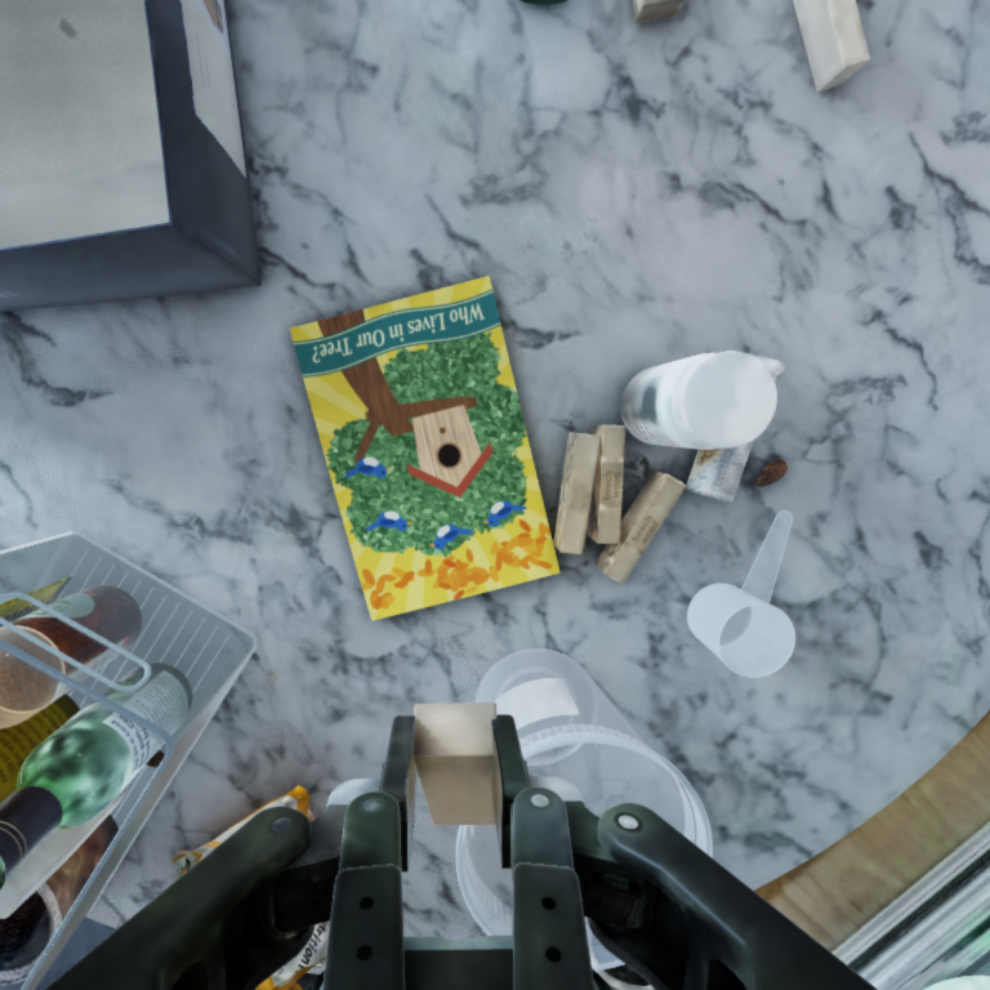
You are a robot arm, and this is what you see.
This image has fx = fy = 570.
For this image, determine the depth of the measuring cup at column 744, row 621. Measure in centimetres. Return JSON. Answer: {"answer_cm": 38.7}
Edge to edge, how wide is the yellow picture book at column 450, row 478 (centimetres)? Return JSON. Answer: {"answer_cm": 12.9}
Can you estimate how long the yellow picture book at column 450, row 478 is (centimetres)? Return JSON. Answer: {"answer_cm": 19.5}
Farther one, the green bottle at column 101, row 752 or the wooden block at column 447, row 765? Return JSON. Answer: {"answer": "green bottle"}
